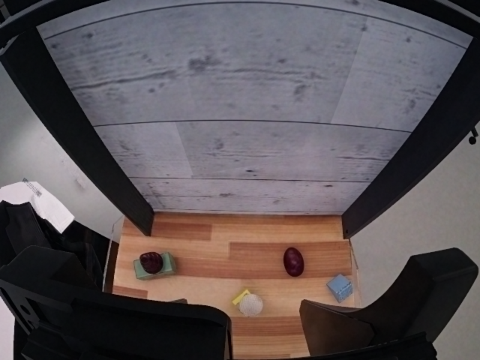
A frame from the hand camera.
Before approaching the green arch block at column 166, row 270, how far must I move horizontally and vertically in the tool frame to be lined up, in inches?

left 4.6 in, down 4.6 in

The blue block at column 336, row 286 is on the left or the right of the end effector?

right

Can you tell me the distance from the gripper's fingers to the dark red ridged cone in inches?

8.5 in

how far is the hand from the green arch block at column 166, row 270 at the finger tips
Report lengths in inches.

9.0 in

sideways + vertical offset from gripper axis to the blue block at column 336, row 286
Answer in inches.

right 5.6 in, down 5.6 in

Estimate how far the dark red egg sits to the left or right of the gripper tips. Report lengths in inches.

right 2.9 in

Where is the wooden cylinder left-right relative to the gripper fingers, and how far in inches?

right 0.3 in

